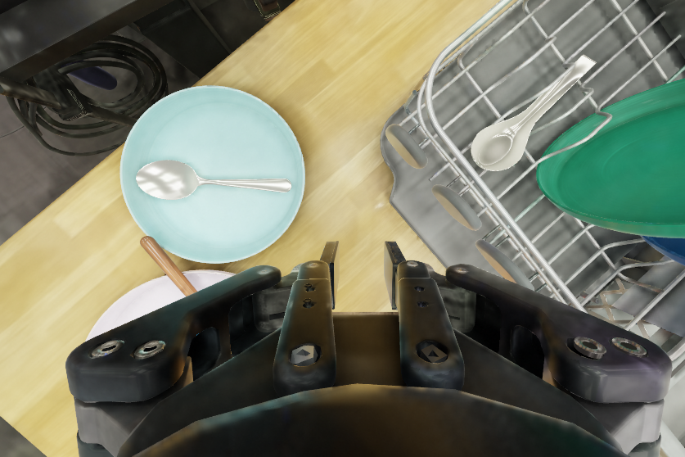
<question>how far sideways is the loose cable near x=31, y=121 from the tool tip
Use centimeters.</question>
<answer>Left 36.2 cm.</answer>
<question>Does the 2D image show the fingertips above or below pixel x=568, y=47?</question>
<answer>Below.</answer>
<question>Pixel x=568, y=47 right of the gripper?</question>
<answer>Yes.</answer>
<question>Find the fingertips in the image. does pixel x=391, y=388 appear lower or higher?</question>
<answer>Lower.</answer>
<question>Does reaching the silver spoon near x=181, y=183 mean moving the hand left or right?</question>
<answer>Left.</answer>
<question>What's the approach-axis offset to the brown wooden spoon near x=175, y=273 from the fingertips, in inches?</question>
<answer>4.2 in.</answer>
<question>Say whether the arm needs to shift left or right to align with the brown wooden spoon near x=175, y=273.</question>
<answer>Left.</answer>
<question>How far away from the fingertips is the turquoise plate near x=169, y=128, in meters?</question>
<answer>0.270 m.</answer>
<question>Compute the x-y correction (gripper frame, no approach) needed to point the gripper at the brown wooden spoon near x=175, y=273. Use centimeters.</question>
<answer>Left 18.7 cm and down 5.7 cm.</answer>
